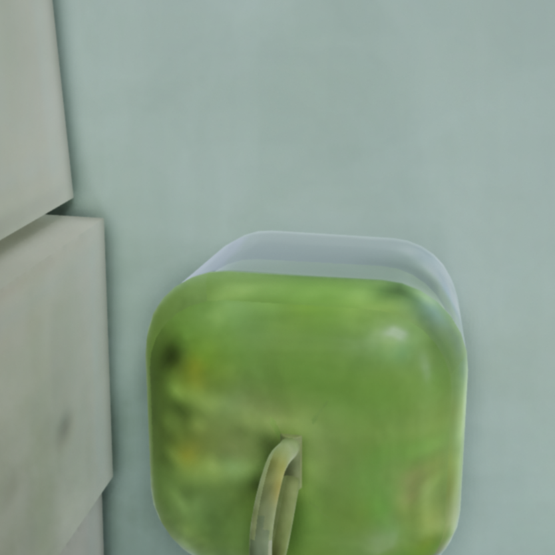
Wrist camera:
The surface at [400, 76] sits 15.7 cm from the camera.
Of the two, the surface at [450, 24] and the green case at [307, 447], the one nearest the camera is the green case at [307, 447].
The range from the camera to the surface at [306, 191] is 16.5 cm.
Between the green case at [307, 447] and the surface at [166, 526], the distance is 2.8 cm.
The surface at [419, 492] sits 13.1 cm from the camera.
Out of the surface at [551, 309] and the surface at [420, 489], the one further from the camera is the surface at [551, 309].
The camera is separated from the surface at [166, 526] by 14.3 cm.
